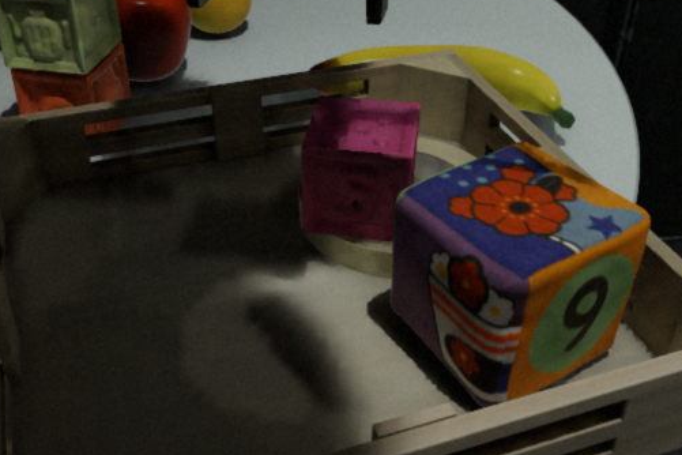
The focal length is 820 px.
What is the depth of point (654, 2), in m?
1.303
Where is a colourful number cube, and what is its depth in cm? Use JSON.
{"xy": [468, 234], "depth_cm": 32.3}
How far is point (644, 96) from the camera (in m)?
1.401
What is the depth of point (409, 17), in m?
0.709
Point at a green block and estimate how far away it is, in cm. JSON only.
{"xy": [44, 12], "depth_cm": 47.7}
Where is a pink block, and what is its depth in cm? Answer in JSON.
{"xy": [370, 161], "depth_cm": 38.9}
